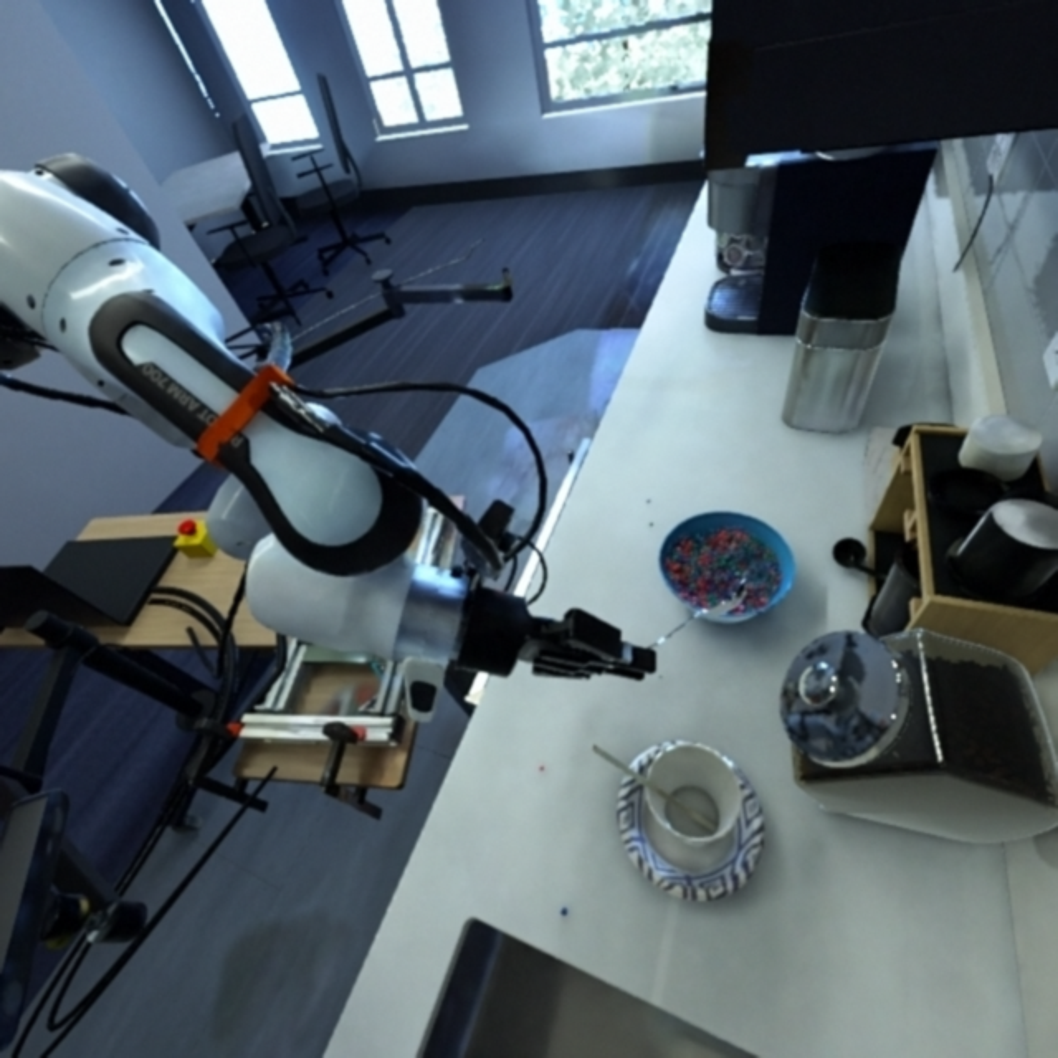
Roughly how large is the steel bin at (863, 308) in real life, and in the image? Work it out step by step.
Actual span ≈ 31.4 cm
Opposite edges: (823, 432), (862, 241)
Span in the image = sqrt((862 - 823)^2 + (432 - 241)^2) = 195 px
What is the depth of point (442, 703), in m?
1.683
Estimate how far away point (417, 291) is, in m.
1.045
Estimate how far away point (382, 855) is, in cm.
143.6
